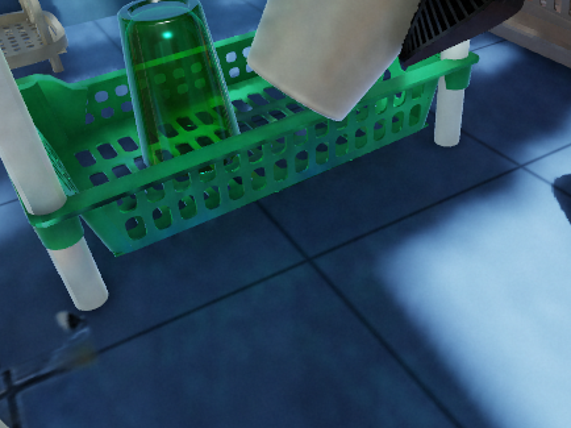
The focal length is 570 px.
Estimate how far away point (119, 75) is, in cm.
50.3
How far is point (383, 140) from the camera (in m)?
0.463
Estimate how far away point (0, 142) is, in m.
0.292
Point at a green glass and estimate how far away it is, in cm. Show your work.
Pixel: (166, 108)
Endpoints: (129, 87), (218, 61)
Apparent span = √((218 - 129)² + (87 - 61)²) = 93 px
True span ≈ 6.8 cm
Distance from the camera = focal length · true span / apparent span = 570 · 6.8 / 93 = 41.7 cm
